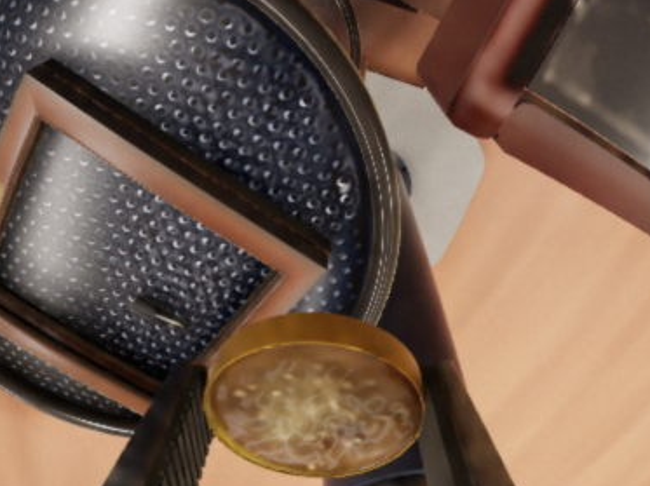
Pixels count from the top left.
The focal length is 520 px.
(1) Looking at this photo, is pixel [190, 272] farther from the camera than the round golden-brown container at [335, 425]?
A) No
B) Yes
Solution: B)
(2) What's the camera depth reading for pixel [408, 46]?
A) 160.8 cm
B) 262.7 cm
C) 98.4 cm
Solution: C)
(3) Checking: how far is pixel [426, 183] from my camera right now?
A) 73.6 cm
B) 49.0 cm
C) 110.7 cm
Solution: C)
